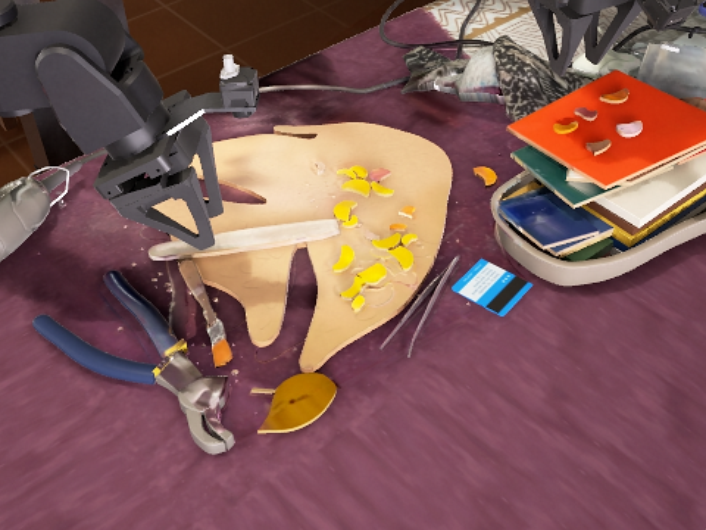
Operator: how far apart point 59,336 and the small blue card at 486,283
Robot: Approx. 373 millimeters.
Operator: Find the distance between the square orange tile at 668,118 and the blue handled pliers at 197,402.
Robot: Approx. 510 millimeters.
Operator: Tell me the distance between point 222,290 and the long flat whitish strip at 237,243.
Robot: Approx. 53 millimeters.
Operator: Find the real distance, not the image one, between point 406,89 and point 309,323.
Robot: Approx. 359 millimeters.
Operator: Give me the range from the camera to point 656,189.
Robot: Approx. 823 millimeters.
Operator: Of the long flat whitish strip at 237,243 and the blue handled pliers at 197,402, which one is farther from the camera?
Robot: The long flat whitish strip.
